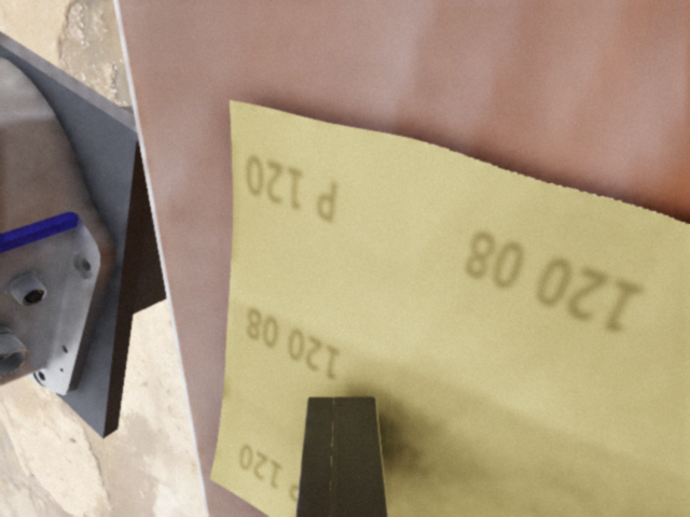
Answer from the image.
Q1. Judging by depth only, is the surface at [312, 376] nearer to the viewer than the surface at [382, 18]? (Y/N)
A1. N

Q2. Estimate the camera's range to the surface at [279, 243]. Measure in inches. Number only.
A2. 3.7

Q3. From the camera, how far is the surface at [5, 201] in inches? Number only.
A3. 8.9

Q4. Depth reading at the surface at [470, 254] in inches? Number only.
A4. 2.9

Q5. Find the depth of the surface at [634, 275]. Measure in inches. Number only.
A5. 2.5

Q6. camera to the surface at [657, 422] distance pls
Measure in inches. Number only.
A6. 2.7

